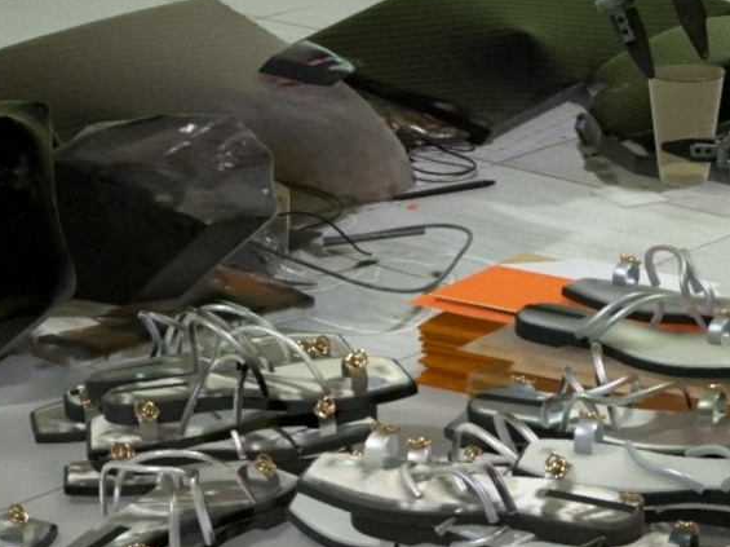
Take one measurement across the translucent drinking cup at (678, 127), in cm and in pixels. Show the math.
Actual span ≈ 10.6 cm
Opposite edges: (669, 183), (689, 62)
Span in pixels = sqrt((689 - 669)^2 + (183 - 62)^2) = 123 px
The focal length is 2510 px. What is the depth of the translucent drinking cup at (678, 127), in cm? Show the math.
Depth = focal length * actual span / span in pixels = 2510 * 10.6 / 123 = 216.3 cm
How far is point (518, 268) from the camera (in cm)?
243.5
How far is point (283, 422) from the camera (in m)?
2.14
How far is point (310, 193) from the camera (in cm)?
285.6
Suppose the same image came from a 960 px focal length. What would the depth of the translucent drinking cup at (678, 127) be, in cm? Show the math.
Depth = focal length * actual span / span in pixels = 960 * 10.6 / 123 = 82.7 cm
